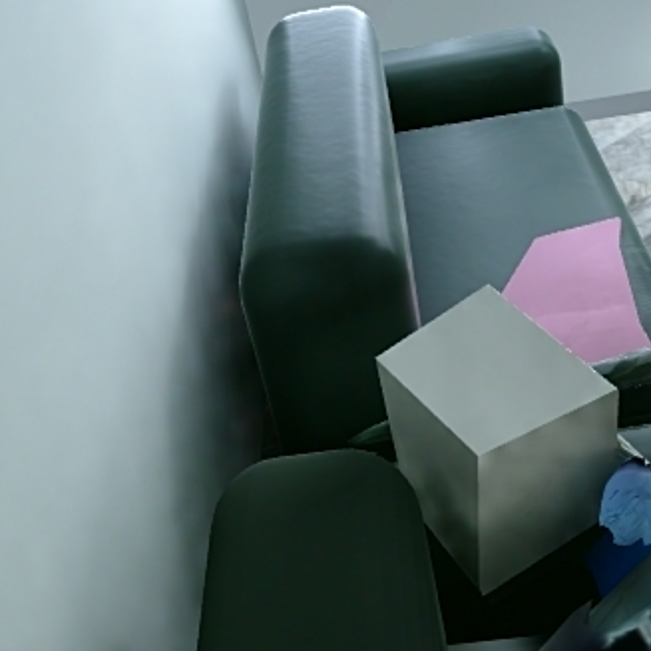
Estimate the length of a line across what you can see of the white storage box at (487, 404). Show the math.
Physical size ~ 45.2 cm
Edge pixels: (432, 320), (574, 537)
Size in pixels = sqrt((574 - 432)**2 + (537 - 320)**2) = 259 px
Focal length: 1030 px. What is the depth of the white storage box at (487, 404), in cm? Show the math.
Distance from the camera = focal length * physical size / size in pixels = 1030 * 45.2 / 259 = 179.8 cm
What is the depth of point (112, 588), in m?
1.657
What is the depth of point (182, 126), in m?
2.682
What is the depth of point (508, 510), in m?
1.695
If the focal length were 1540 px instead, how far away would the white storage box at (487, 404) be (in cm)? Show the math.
Distance from the camera = focal length * physical size / size in pixels = 1540 * 45.2 / 259 = 268.8 cm
